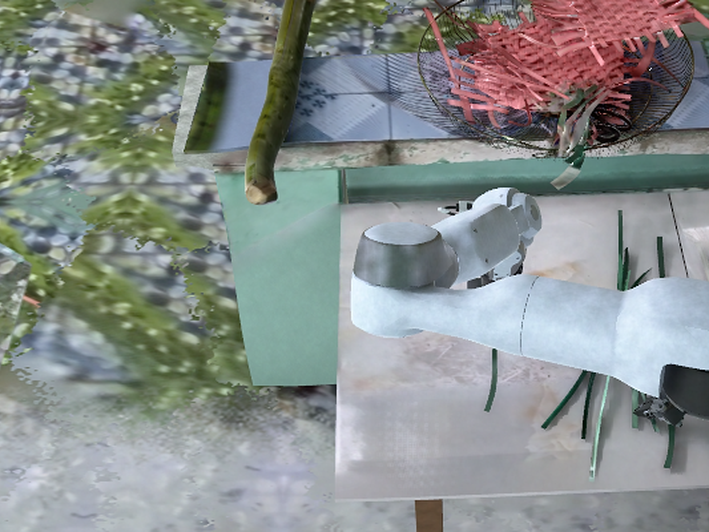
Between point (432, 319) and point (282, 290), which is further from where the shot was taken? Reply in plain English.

The farther one is point (282, 290).

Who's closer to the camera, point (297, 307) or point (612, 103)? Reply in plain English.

Point (612, 103), by the look of it.

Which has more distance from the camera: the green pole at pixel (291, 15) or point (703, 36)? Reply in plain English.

Point (703, 36) is further.

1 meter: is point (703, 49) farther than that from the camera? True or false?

true

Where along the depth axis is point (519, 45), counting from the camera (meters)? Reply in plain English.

Close to 2.07 meters.

